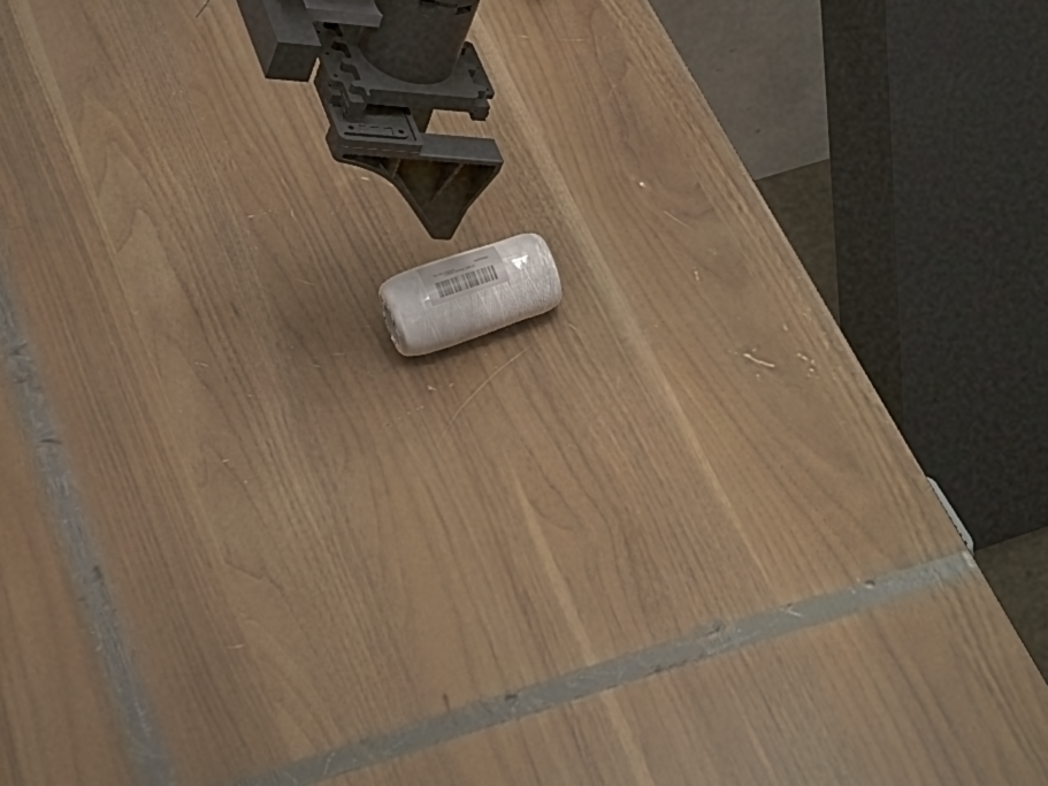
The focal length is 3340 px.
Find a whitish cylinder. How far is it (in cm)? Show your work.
Pixel: (476, 310)
Edge pixels: (385, 322), (555, 266)
Apparent size = √((555 - 385)² + (322 - 266)²) = 179 px
Real size ≈ 10.9 cm
Distance from the camera = focal length × real size / apparent size = 3340 × 10.9 / 179 = 203.4 cm
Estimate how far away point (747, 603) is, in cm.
185.1
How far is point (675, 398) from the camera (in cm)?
197.0
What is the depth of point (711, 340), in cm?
200.3
